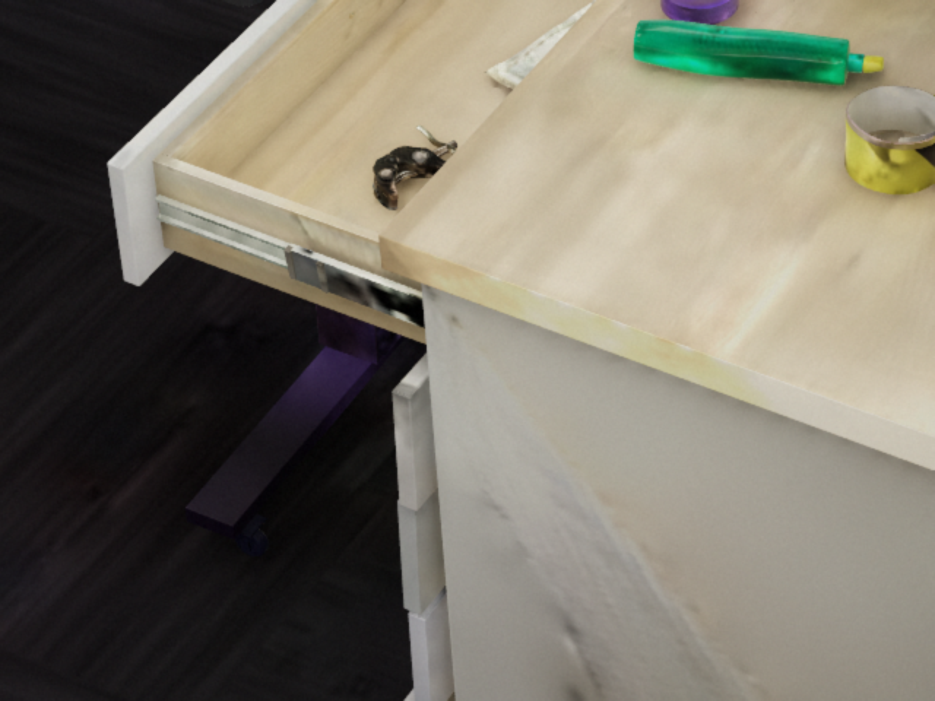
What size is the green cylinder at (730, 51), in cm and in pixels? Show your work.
Real size: about 20.1 cm
Endpoints: (634, 42), (863, 64)
Size in the image = sqrt((863 - 634)^2 + (64 - 42)^2) = 230 px
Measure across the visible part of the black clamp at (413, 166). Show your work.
Real size: about 3.8 cm
Endpoints: (395, 148), (423, 177)
Size in the image = sqrt((423 - 395)^2 + (177 - 148)^2) = 40 px
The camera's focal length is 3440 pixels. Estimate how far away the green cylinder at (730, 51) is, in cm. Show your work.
Depth = focal length * real size / size in the image = 3440 * 20.1 / 230 = 300.6 cm
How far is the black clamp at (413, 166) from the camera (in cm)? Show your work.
Depth = focal length * real size / size in the image = 3440 * 3.8 / 40 = 326.8 cm
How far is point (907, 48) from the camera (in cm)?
304.2
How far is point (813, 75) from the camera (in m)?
3.00
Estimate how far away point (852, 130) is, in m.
2.88
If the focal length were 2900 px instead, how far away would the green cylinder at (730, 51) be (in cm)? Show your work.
Depth = focal length * real size / size in the image = 2900 * 20.1 / 230 = 253.4 cm
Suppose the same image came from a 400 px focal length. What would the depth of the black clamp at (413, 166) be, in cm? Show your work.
Depth = focal length * real size / size in the image = 400 * 3.8 / 40 = 38.0 cm
